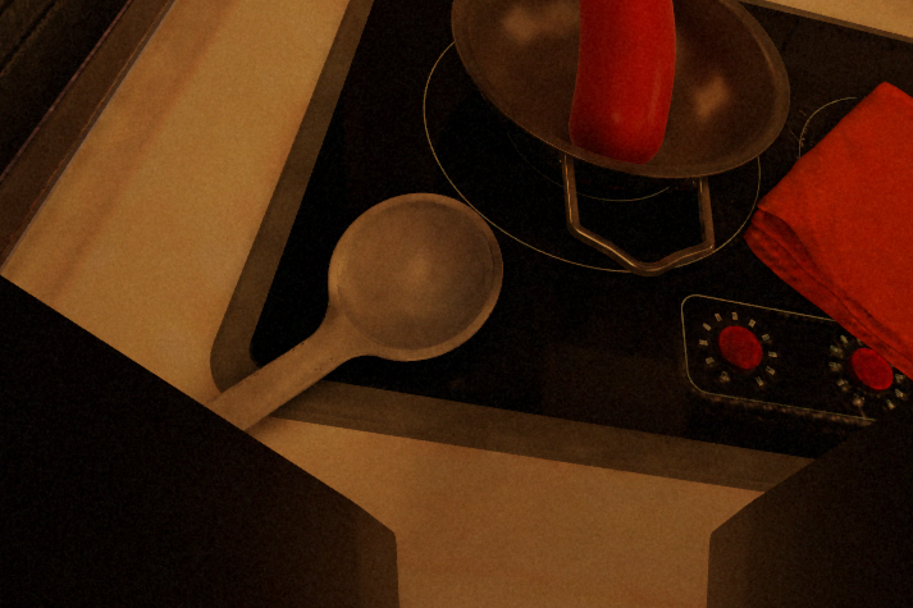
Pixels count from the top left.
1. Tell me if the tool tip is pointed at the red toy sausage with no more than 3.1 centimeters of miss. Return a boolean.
false
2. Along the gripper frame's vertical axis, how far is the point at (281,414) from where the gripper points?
down 1.7 centimeters
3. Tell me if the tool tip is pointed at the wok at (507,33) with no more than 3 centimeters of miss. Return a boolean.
false
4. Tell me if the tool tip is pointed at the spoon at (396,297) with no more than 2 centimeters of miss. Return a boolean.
false
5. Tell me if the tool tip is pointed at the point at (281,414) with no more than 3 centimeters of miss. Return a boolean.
false
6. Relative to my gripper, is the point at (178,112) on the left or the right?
left
